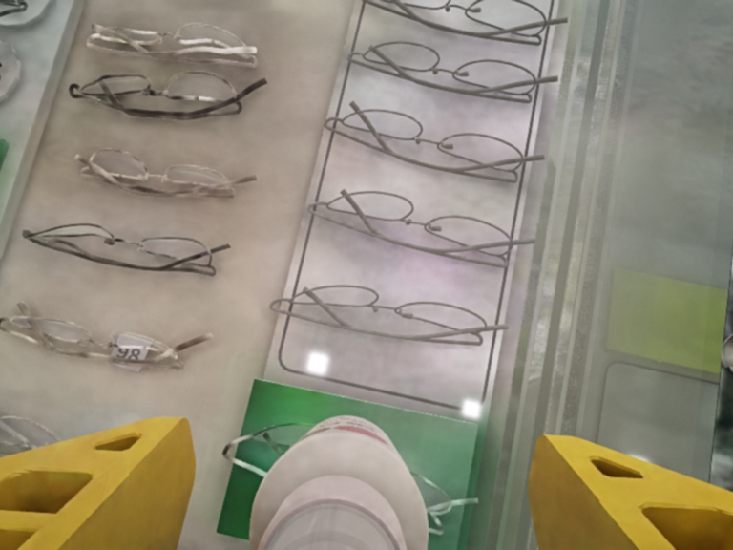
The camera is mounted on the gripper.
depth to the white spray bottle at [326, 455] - 87 millimeters.
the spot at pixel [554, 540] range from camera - 86 millimeters.
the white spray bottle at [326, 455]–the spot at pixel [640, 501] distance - 42 millimeters.
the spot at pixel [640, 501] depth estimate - 71 millimeters.
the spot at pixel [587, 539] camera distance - 74 millimeters.
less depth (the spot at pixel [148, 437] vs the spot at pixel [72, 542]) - The spot at pixel [72, 542].
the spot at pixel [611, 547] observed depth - 68 millimeters.
